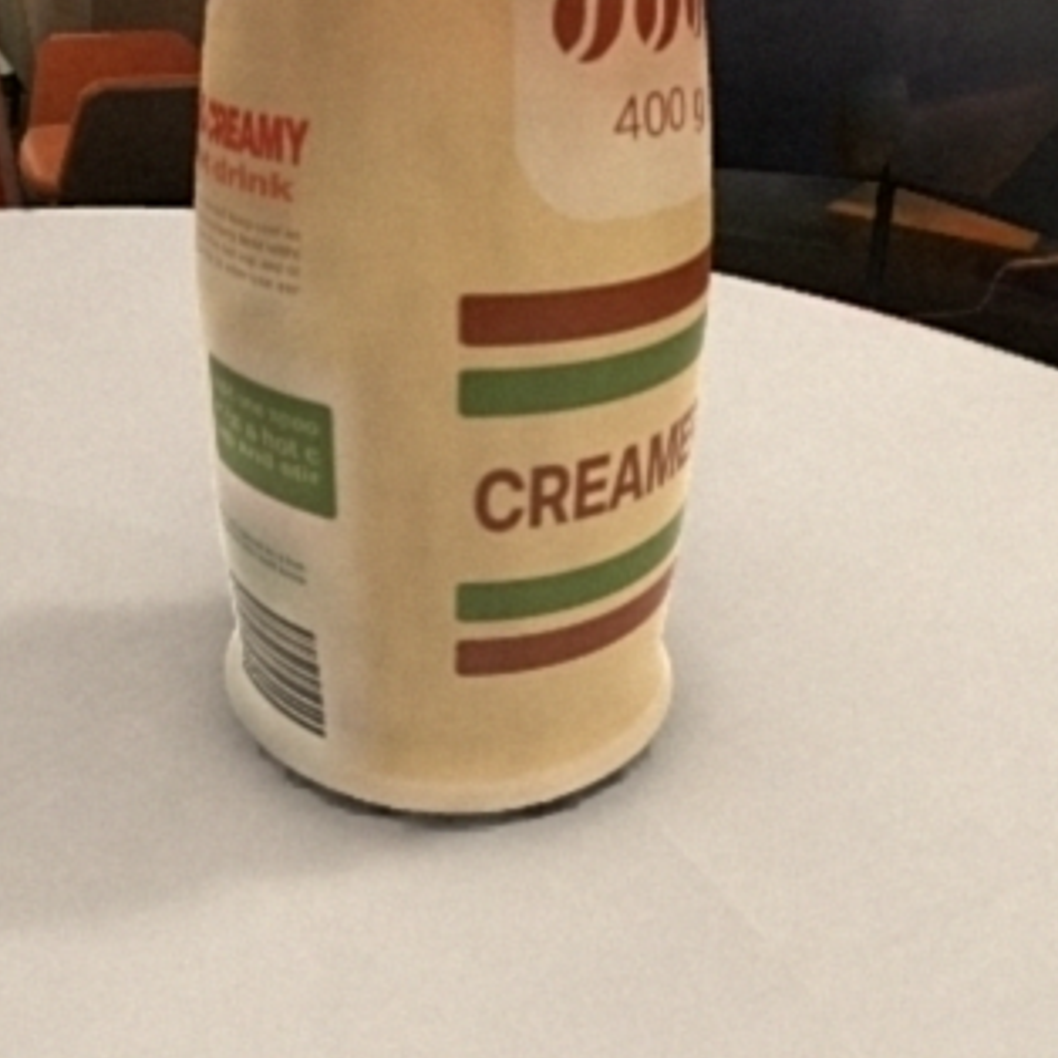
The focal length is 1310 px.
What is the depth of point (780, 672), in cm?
21.9
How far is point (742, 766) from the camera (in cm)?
19.6
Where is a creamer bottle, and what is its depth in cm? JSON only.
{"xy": [510, 116], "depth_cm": 14.1}
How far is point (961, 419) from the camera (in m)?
0.320
